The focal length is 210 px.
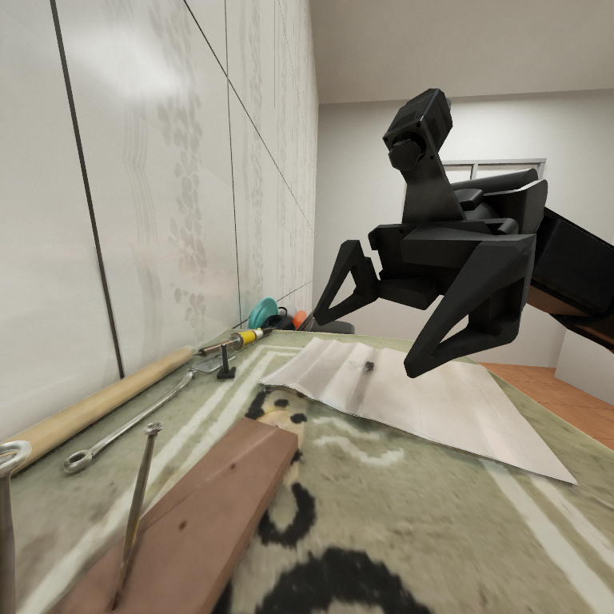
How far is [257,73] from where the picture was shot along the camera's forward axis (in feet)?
1.998

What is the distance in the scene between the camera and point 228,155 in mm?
470

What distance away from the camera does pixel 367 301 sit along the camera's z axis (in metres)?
0.213

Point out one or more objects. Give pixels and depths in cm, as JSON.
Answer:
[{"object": "white sheet", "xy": [484, 422], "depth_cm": 21.9}, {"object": "wooden dowel", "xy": [47, 428], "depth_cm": 16.5}, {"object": "soldering iron", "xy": [241, 340], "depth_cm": 37.9}]

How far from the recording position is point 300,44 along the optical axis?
1163 millimetres

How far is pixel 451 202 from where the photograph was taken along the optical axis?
0.461ft

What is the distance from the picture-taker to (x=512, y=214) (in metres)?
0.158

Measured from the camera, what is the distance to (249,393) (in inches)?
10.38

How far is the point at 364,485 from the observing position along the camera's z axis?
158mm

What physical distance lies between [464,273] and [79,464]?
0.285m

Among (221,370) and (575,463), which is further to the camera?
(221,370)

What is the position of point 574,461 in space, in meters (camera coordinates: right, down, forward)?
(0.232, 0.134, 0.185)

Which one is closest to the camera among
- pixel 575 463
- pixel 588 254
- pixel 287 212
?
pixel 575 463

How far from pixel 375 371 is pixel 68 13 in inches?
19.31

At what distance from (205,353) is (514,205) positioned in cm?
37.0

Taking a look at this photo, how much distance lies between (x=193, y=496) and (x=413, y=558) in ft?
0.435

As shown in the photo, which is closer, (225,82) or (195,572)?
(195,572)

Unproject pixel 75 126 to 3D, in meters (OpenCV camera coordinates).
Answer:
(-0.214, -0.166, 0.196)
